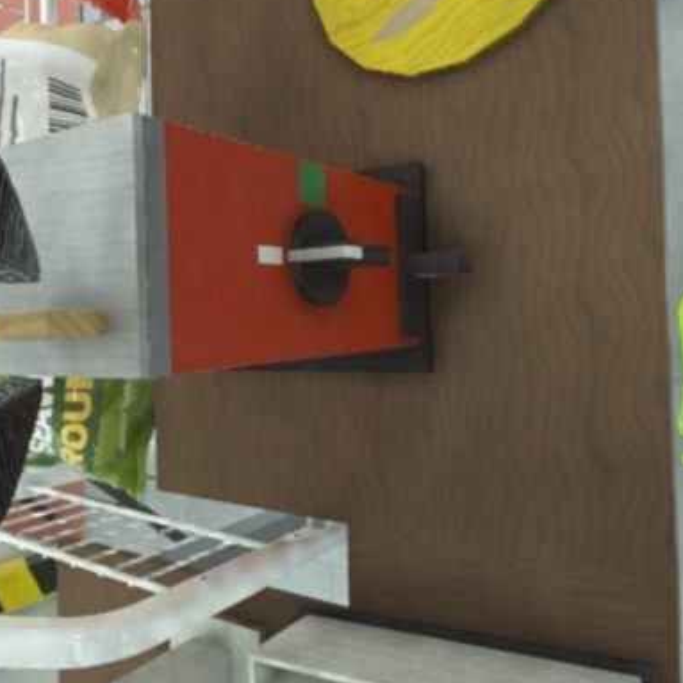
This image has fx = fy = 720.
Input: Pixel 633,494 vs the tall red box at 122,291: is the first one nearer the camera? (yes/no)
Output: no
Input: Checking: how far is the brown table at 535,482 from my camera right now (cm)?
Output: I'd say 34 centimetres.
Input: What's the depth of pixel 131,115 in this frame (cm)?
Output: I'd say 20 centimetres.
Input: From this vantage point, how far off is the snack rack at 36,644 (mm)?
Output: About 285 millimetres from the camera.
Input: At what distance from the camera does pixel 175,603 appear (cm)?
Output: Pixel 175,603 sits about 32 centimetres away.
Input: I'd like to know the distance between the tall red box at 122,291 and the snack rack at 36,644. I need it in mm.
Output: My estimate is 166 millimetres.
